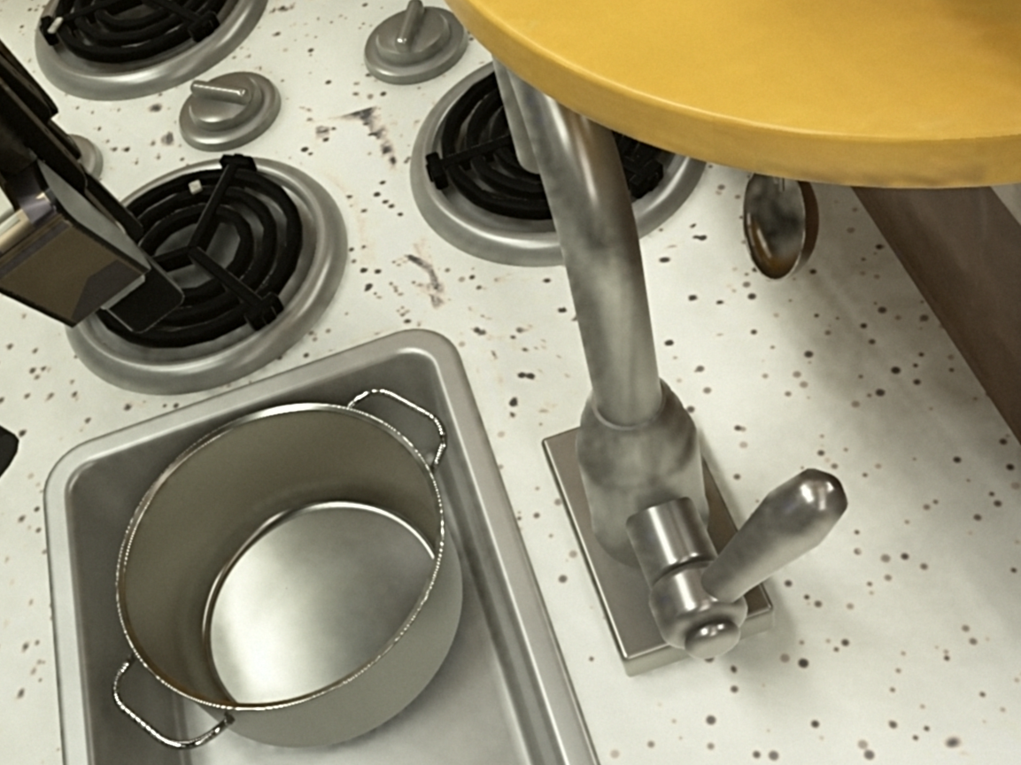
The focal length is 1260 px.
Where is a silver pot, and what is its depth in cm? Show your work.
Position in the image: (267, 596)
Endpoints: (283, 405), (288, 748)
Span in pixels = √((288 - 283)² + (748 - 405)²) = 343 px
Real span ≈ 13.4 cm
Depth = focal length · real span / span in pixels = 1260 · 13.4 / 343 = 49.2 cm
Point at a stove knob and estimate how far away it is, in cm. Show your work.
Position in the image: (242, 112)
Endpoints: (178, 122), (281, 100)
Span in pixels = √((281 - 178)² + (122 - 100)²) = 105 px
Real span ≈ 5.3 cm
Depth = focal length · real span / span in pixels = 1260 · 5.3 / 105 = 63.6 cm
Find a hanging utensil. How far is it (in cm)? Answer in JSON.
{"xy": [777, 229], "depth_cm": 42.3}
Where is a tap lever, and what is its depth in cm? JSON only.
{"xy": [706, 599], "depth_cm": 36.5}
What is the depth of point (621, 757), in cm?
40.6
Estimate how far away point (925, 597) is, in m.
0.413
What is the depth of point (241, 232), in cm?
55.3
